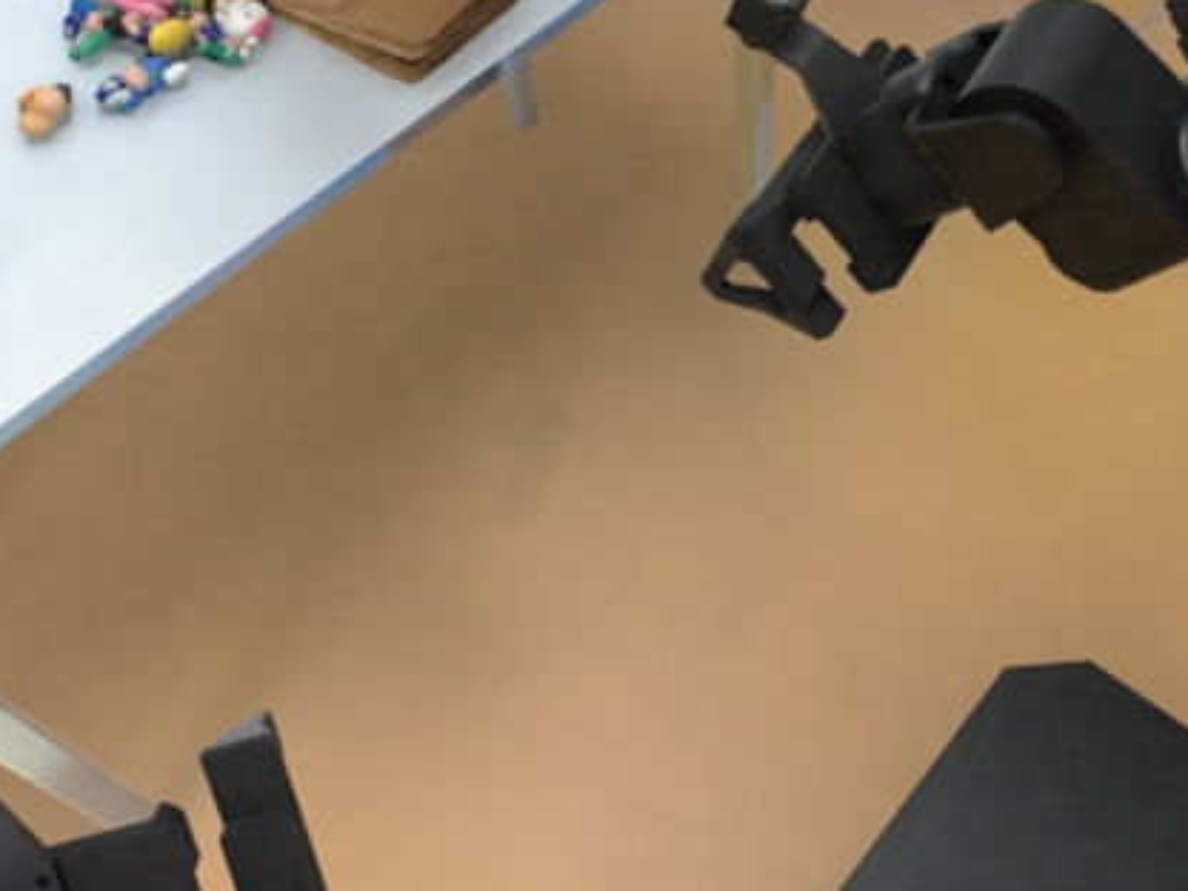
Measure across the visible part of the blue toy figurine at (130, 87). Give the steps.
Actual span ≈ 6.9 cm
Endpoints: (106, 103), (173, 61)
Span in pixels = √((173 − 106)² + (103 − 61)²) = 79 px
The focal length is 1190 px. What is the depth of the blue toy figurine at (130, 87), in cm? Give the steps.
Distance from the camera = focal length × actual span ÷ span in pixels = 1190 × 6.9 ÷ 79 = 103.9 cm
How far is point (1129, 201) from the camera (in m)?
0.437
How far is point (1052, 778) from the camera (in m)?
1.141
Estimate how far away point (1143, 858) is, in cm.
109.7
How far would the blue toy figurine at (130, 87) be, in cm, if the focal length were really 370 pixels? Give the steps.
Distance from the camera = focal length × actual span ÷ span in pixels = 370 × 6.9 ÷ 79 = 32.3 cm
